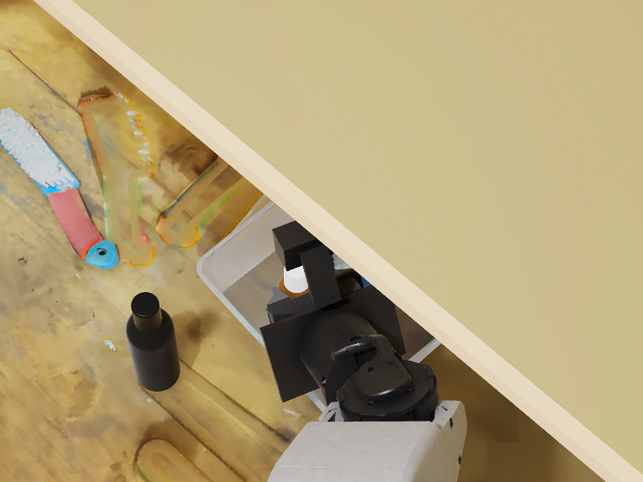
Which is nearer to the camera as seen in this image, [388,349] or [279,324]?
[388,349]

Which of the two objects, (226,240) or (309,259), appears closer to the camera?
(309,259)

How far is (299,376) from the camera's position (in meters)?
1.008

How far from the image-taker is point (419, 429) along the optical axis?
0.828 meters

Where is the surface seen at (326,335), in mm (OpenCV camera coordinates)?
(3, 68, 969)

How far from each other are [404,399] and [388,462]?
0.272ft

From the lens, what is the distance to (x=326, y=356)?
37.49 inches

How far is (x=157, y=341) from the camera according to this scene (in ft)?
3.343

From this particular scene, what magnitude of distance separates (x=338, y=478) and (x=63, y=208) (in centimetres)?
47.6

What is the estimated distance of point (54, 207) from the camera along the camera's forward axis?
117.0cm

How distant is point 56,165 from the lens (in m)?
1.167

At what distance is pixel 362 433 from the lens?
836 mm

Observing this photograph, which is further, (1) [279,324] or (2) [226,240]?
(2) [226,240]

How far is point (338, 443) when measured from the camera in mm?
826

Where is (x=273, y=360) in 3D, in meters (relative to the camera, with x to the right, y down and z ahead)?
(-0.035, 0.088, 0.994)

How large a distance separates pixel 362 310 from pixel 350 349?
0.079m

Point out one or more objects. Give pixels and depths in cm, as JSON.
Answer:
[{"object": "black bottle", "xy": [158, 348], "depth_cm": 102.5}]

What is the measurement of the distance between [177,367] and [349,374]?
8.06 inches
